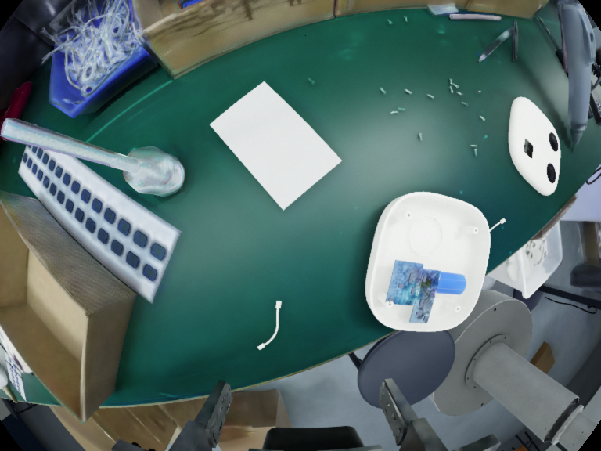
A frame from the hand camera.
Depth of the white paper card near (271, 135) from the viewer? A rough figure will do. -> I'd say 7 inches.
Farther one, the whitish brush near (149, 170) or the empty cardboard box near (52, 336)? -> The empty cardboard box, it's more distant.
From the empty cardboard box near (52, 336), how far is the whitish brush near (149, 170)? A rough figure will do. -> Approximately 12 inches.
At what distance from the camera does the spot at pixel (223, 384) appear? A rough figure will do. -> Roughly 4 inches from the viewpoint.
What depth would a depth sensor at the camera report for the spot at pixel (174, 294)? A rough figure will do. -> The camera is 8 inches from the spot at pixel (174, 294).
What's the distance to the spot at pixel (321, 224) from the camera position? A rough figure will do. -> 8 inches.
